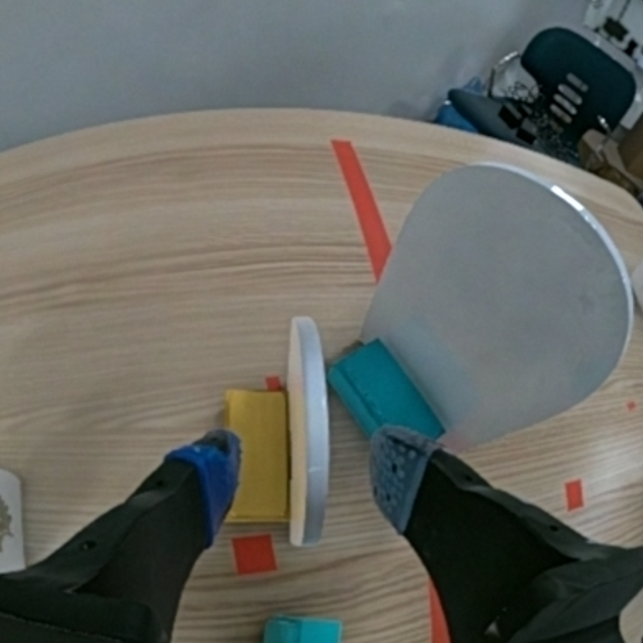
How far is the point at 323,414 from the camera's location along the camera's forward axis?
0.324ft

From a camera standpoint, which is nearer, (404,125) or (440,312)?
(440,312)

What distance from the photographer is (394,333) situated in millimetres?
197

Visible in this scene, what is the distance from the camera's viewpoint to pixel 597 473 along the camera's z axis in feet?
0.72

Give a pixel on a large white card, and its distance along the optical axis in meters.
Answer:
[517, 282], 0.118 meters

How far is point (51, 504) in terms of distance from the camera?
5.85 inches

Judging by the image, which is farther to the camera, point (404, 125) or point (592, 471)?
point (404, 125)

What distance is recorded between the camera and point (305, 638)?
11.5 cm

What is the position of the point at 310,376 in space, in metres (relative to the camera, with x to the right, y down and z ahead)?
(-0.003, 0.015, 0.104)

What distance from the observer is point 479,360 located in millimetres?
150

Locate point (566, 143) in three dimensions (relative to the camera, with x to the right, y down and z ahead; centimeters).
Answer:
(90.5, -69.1, 112.3)

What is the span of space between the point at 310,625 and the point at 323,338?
0.509 ft

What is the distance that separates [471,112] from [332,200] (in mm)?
1125

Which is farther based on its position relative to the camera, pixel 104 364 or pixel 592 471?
pixel 592 471

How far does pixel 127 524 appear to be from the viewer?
0.05m

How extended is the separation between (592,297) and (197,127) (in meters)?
0.35

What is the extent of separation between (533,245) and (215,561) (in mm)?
189

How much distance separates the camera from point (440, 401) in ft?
0.61
